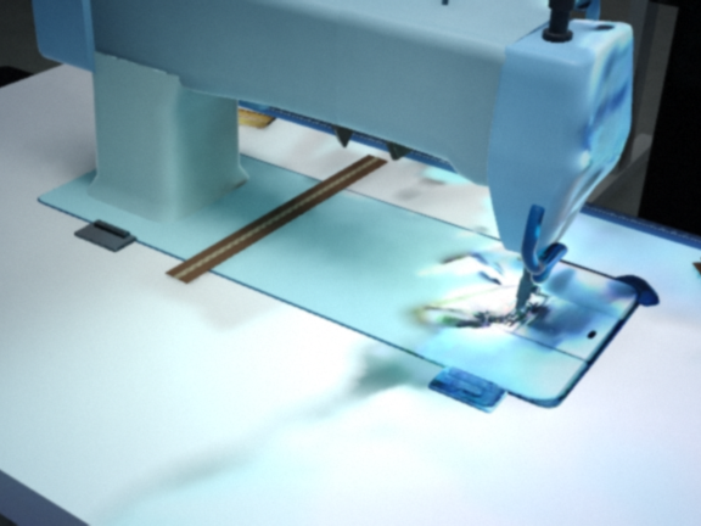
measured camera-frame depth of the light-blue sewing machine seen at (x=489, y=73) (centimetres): 64.6
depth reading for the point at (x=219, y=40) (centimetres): 76.0
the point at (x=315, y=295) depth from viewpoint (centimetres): 77.7
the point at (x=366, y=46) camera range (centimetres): 69.0
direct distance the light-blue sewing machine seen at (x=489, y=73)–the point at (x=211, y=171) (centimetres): 32.1
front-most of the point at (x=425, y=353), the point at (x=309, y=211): point at (x=425, y=353)
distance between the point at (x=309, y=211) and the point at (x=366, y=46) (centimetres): 22.7
